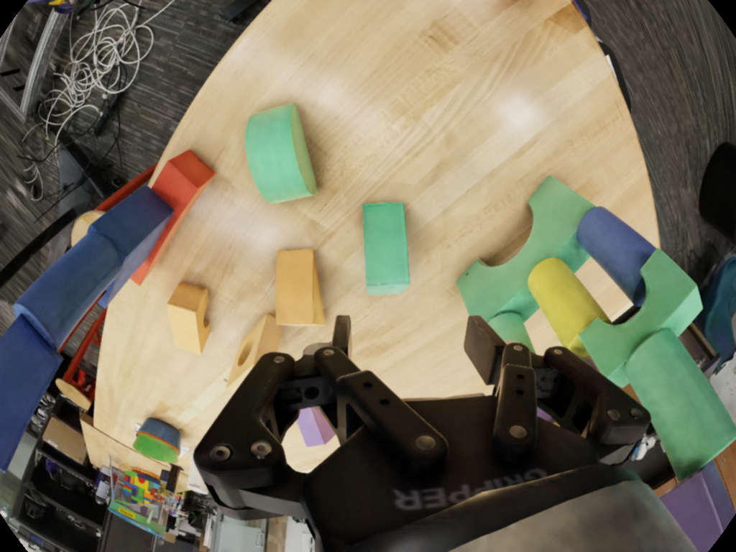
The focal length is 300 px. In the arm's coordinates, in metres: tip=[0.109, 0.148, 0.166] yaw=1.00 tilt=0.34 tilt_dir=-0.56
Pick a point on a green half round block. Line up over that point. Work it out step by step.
Green half round block: at (290, 157)
Where the gripper would land: (389, 231)
Error right in the image: about -0.076 m
Error up in the image: about 0.068 m
Image right, in the arm's axes = (cos(yaw), sin(yaw)) = (cos(1.00), sin(1.00)) = (0.540, 0.841)
Image up, in the arm's axes = (-sin(yaw), cos(yaw)) = (-0.841, 0.540)
Move = error right * image right + error up * image up = -0.076 * (0.540, 0.841) + 0.068 * (-0.841, 0.540) = (-0.098, -0.027) m
Target = tip + move = (0.109, 0.148) + (-0.098, -0.027) = (0.011, 0.121) m
Length of the move = sqrt((-0.098)^2 + (-0.027)^2) = 0.102 m
Lined up before the move (within 0.02 m)? 0.102 >= 0.02, so no
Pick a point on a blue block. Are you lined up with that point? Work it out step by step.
Blue block: at (136, 230)
Where the gripper would land: (389, 231)
Error right in the image: about -0.189 m
Error up in the image: about 0.038 m
Image right, in the arm's axes = (cos(yaw), sin(yaw)) = (cos(1.00), sin(1.00)) = (0.540, 0.841)
Image up, in the arm's axes = (-sin(yaw), cos(yaw)) = (-0.841, 0.540)
Move = error right * image right + error up * image up = -0.189 * (0.540, 0.841) + 0.038 * (-0.841, 0.540) = (-0.134, -0.138) m
Target = tip + move = (0.109, 0.148) + (-0.134, -0.138) = (-0.025, 0.010) m
Length of the move = sqrt((-0.134)^2 + (-0.138)^2) = 0.192 m
Lined up (within 0.02 m)? 0.192 >= 0.02, so no
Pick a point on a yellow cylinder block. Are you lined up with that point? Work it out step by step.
Yellow cylinder block: at (559, 290)
Where the gripper would land: (389, 231)
Error right in the image: about 0.113 m
Error up in the image: about 0.009 m (measured in the arm's xy plane; from this camera angle, the point appears below the landing spot)
Image right, in the arm's axes = (cos(yaw), sin(yaw)) = (cos(1.00), sin(1.00)) = (0.540, 0.841)
Image up, in the arm's axes = (-sin(yaw), cos(yaw)) = (-0.841, 0.540)
Move = error right * image right + error up * image up = 0.113 * (0.540, 0.841) + 0.009 * (-0.841, 0.540) = (0.053, 0.100) m
Target = tip + move = (0.109, 0.148) + (0.053, 0.100) = (0.162, 0.248) m
Length of the move = sqrt(0.053^2 + 0.100^2) = 0.113 m
Lined up (within 0.02 m)? 0.113 >= 0.02, so no
